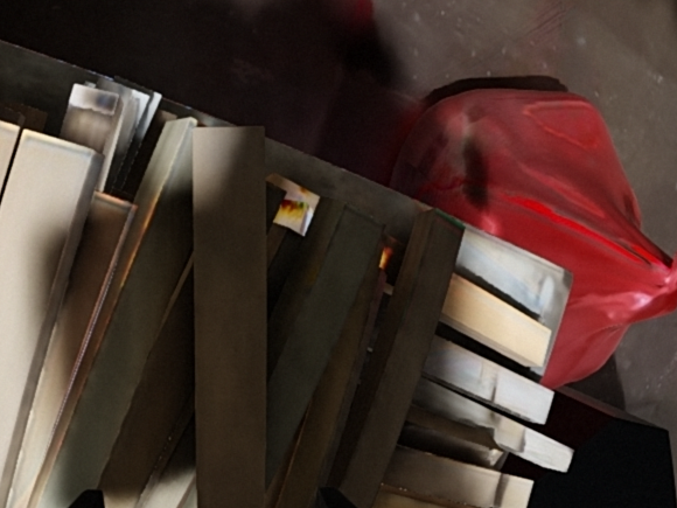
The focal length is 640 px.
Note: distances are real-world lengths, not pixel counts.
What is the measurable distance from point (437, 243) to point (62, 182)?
14.3cm

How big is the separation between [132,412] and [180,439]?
0.051 ft

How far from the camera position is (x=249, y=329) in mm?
140

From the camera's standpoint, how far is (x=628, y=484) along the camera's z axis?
0.524 m

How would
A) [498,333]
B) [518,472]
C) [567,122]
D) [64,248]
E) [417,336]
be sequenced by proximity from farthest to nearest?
[567,122] → [518,472] → [498,333] → [417,336] → [64,248]

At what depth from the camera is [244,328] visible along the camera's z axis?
0.140 m

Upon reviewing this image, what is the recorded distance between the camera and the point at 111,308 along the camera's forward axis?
13.8 cm

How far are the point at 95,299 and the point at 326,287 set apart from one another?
0.057 metres

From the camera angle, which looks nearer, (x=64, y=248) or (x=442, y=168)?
(x=64, y=248)

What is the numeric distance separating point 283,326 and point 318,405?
4.7 cm

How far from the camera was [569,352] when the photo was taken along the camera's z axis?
0.500 metres

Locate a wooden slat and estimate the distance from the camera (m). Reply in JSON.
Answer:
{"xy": [225, 406], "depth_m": 0.140}

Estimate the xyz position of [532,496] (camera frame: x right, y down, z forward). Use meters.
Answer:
(0.165, 0.194, 0.481)

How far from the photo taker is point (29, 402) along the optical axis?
127 millimetres

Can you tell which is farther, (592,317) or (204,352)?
(592,317)

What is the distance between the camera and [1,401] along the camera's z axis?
0.119 m

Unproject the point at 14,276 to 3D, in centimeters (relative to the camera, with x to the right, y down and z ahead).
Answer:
(-6.6, 0.5, 11.8)

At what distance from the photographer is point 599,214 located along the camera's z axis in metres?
0.456
